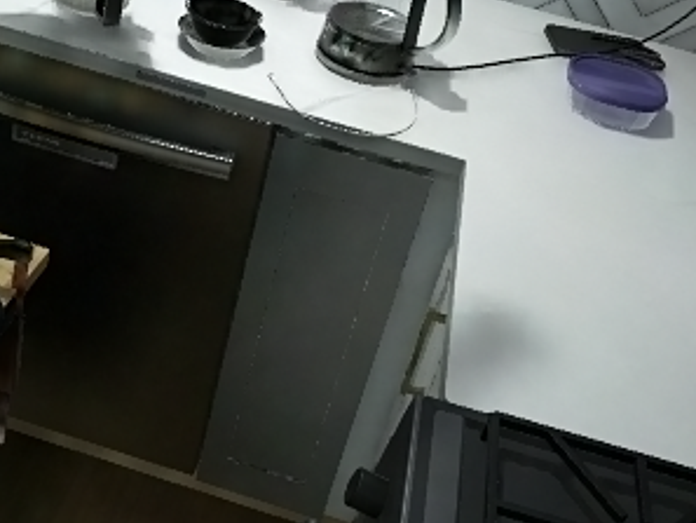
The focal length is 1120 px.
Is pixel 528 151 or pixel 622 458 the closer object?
pixel 622 458

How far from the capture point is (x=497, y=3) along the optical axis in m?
2.09

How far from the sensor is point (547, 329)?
1.32m

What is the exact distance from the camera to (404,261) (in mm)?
1720

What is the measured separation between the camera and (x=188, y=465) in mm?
2048

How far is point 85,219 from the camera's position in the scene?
5.836ft

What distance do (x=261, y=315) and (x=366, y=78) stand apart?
422mm

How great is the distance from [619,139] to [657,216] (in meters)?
0.21

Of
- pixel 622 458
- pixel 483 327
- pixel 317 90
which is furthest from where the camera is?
pixel 317 90

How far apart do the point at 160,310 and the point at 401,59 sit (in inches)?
22.63

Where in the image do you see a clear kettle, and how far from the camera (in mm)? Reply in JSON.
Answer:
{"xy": [390, 1], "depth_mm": 1627}

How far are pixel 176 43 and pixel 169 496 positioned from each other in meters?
0.93

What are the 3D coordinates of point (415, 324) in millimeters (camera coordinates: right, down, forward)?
(106, 98, 1807)

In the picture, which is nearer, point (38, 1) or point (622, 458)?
point (622, 458)

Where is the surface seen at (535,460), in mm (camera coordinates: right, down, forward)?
(183, 194, 1145)

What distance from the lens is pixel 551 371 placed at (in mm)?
1260

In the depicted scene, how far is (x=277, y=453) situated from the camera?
200.0 centimetres

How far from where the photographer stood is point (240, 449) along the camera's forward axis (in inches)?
79.13
